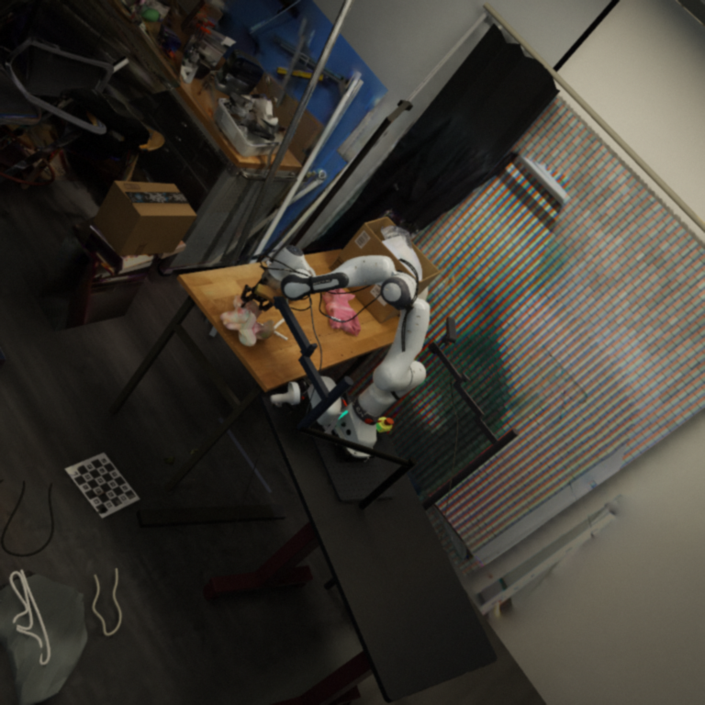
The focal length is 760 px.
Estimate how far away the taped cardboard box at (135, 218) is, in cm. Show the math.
Actual size ≈ 45.4 cm
Endpoints: (93, 218), (196, 218)
Apparent size = 196 − 93 = 103 px
Distance from the camera = focal length × actual size ÷ apparent size = 760 × 45.4 ÷ 103 = 335.0 cm
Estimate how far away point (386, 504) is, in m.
2.982
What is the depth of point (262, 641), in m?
3.232
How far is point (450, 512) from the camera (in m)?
4.195
